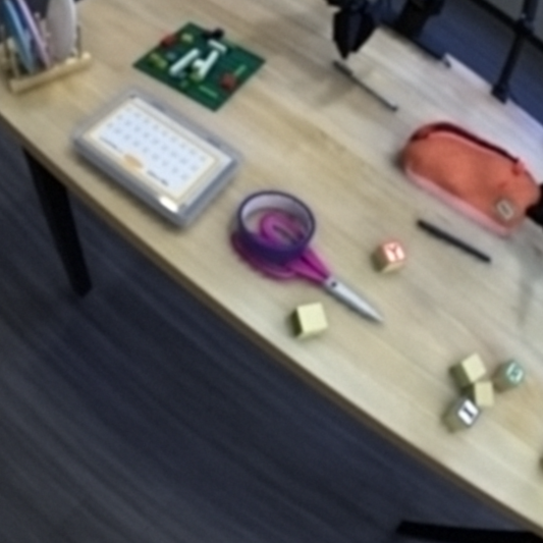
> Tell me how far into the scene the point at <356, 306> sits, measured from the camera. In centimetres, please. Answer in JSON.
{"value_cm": 53.2}
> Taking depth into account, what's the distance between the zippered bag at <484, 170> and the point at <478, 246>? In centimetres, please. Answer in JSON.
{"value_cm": 11.4}
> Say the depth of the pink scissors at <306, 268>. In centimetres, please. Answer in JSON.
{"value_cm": 52.8}
